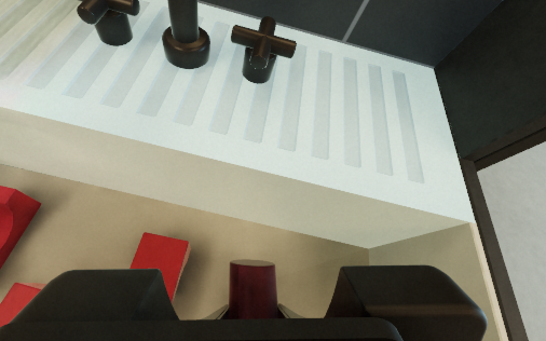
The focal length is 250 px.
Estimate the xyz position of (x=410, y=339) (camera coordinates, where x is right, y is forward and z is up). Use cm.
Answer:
(2.2, 4.3, -2.7)

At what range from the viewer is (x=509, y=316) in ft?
0.39

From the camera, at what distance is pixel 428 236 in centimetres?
16.0

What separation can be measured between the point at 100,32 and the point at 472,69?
0.22 m

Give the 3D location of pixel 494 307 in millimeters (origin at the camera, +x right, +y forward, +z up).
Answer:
(95, 120, -58)

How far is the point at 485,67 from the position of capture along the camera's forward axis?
15.1 cm

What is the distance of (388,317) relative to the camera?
41 mm

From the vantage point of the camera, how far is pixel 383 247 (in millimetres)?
199

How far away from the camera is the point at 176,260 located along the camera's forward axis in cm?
15.0

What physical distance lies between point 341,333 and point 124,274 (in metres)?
0.04

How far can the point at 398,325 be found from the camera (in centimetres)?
4.2

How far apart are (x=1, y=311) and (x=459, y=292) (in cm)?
19.2

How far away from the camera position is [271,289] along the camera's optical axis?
0.14m

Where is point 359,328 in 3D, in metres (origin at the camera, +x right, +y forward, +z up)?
(0.012, 0.037, -0.022)

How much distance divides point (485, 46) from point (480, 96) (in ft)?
0.10

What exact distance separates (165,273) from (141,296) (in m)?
0.12

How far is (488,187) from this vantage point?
91.6cm
